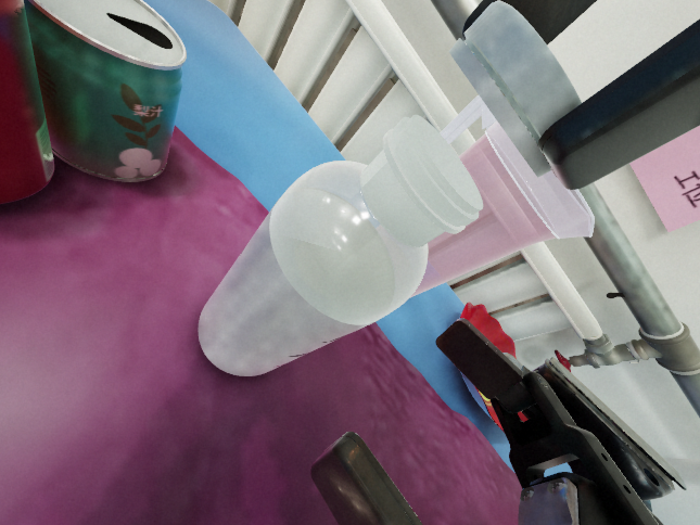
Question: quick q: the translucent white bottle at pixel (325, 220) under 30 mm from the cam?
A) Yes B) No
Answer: B) No

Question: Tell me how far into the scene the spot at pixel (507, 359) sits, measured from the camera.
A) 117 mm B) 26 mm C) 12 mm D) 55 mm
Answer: A) 117 mm

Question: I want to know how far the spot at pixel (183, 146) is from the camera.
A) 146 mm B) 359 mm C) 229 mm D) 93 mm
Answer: C) 229 mm

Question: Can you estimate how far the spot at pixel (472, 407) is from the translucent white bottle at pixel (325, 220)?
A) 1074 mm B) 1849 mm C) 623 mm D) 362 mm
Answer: D) 362 mm

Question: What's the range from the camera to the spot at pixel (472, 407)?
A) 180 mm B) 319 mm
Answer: B) 319 mm

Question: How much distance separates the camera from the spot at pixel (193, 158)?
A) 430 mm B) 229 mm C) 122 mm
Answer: B) 229 mm

